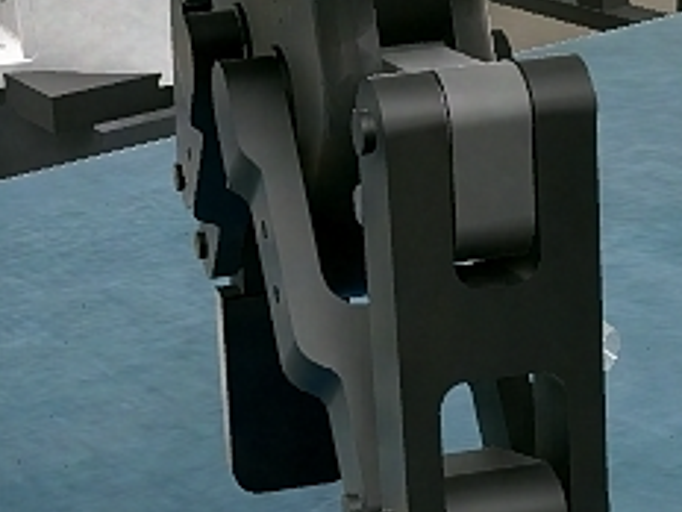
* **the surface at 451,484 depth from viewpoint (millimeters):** 240
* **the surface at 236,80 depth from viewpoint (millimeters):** 271
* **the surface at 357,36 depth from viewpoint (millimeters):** 250
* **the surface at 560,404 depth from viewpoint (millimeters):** 239
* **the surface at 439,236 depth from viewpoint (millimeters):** 228
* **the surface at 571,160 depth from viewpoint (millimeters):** 230
